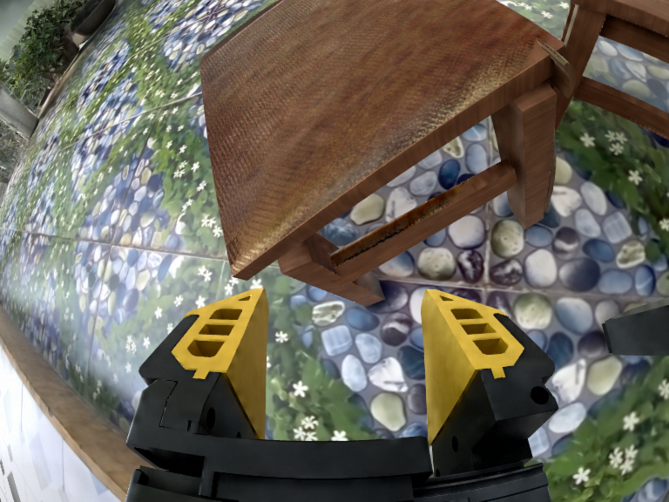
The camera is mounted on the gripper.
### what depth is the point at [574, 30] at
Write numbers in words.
twenty-two centimetres

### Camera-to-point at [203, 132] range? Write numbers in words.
sixty-eight centimetres

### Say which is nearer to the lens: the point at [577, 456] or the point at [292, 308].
the point at [577, 456]

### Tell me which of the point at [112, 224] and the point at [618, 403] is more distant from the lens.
the point at [112, 224]

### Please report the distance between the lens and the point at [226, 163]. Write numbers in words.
twenty-four centimetres

